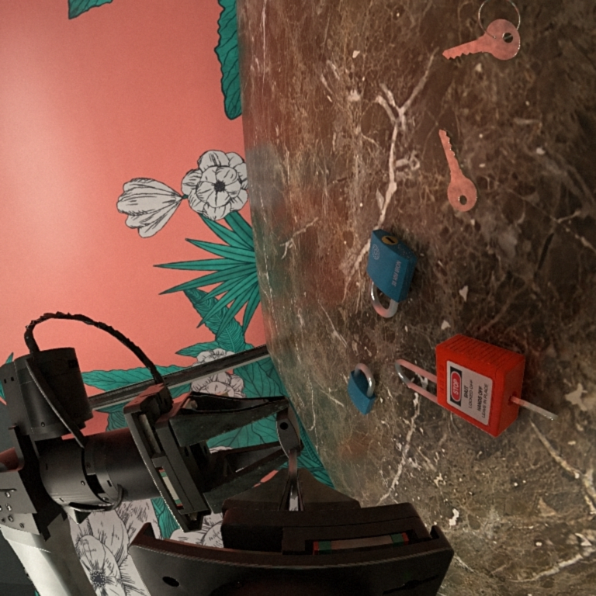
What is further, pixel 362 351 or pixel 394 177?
pixel 362 351

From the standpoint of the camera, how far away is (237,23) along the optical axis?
30.6 centimetres

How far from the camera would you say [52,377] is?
0.158m

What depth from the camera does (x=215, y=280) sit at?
2.256ft

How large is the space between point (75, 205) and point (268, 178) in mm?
375

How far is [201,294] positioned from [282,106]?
1.686ft

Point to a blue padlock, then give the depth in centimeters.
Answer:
(397, 267), 17.1 centimeters

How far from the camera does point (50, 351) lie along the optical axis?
0.162 meters

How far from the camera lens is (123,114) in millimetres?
371

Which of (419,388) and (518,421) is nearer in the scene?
(518,421)

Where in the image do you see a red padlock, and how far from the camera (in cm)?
(470, 362), 12.3 cm

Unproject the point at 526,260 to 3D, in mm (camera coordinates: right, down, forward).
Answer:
(96, -16, 100)

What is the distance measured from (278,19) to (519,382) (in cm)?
35.8

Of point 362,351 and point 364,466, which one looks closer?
point 362,351

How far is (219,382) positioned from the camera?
858 millimetres

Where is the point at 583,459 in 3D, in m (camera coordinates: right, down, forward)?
(0.131, 0.074, 0.078)

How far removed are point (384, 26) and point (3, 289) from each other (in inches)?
30.86

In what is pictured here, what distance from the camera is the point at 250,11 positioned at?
25.5 centimetres

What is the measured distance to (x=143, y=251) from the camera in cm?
56.0
